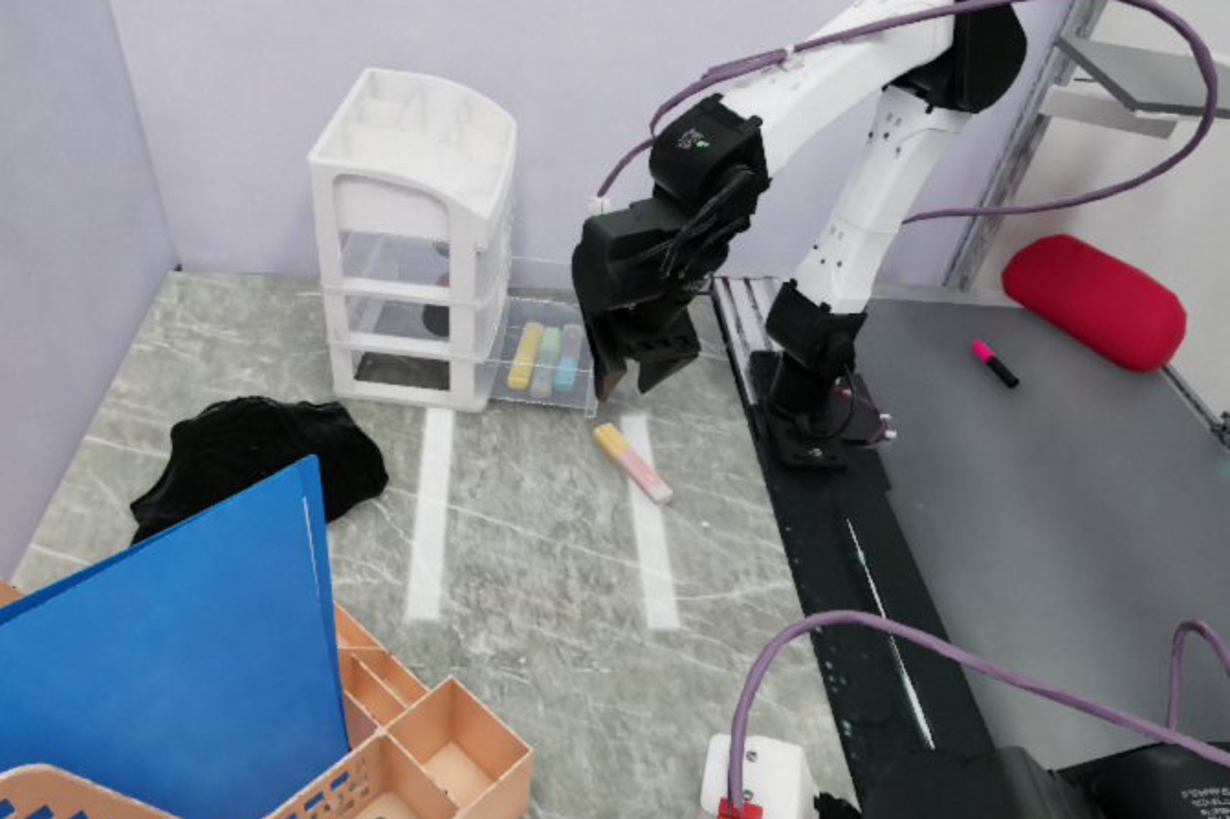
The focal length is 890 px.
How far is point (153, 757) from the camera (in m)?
0.470
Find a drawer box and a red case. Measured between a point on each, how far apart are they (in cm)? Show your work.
Drawer box: pixel (374, 259), depth ≈ 86.5 cm
Red case: pixel (1049, 272), depth ≈ 114.9 cm
Offset in the image plane ≈ 82.9 cm
Depth offset = 114.9 − 86.5 = 28.4 cm
Total distance = √(offset in the image plane² + depth offset²) = √(82.9² + 28.4²) = 87.6 cm
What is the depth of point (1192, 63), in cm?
90.9
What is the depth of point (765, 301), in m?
1.164
